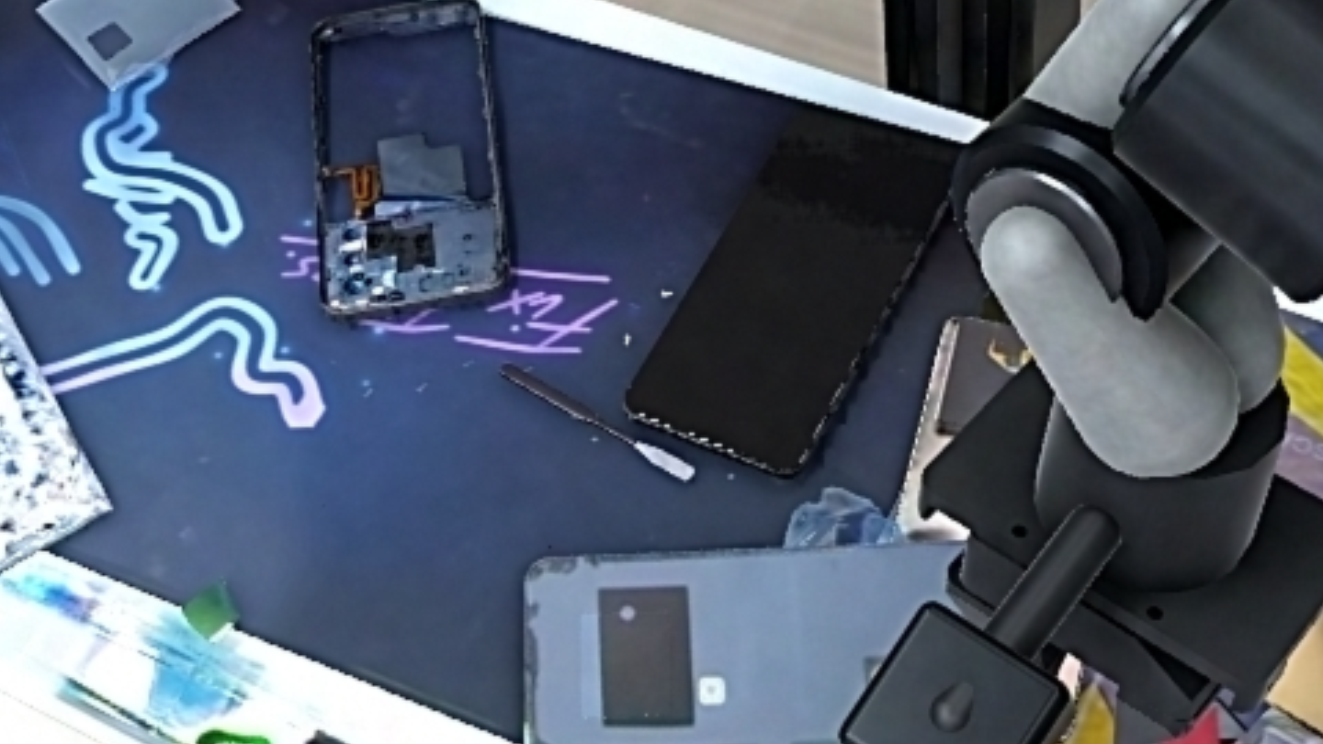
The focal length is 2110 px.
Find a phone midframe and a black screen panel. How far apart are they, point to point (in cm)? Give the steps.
Phone midframe: at (428, 232), depth ~ 84.7 cm
Black screen panel: at (842, 213), depth ~ 82.1 cm
Difference across the image ~ 16.4 cm
Depth difference = 84.7 - 82.1 = 2.6 cm
Straight-line distance = sqrt(difference across the image**2 + depth difference**2) = sqrt(16.4**2 + 2.6**2) = 16.6 cm
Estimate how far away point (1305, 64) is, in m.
0.423
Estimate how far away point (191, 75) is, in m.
0.922
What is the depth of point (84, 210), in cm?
88.1
